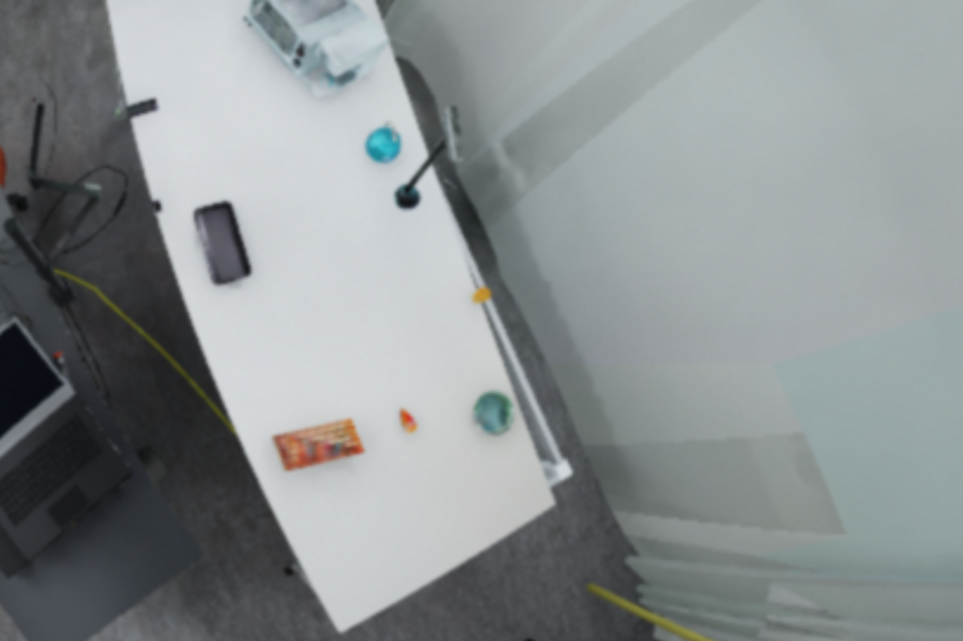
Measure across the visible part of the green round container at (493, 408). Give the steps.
True span ≈ 14.0 cm
Edge pixels: (493, 390), (493, 435)
Span in pixels = 435 − 390 = 45 px
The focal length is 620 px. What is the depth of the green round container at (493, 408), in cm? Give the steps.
Depth = focal length × true span ÷ span in pixels = 620 × 14.0 ÷ 45 = 192.9 cm
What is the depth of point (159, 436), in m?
2.038
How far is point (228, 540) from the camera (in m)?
2.076
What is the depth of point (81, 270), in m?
2.000
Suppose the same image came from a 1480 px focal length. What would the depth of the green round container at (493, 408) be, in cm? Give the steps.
Depth = focal length × true span ÷ span in pixels = 1480 × 14.0 ÷ 45 = 460.4 cm
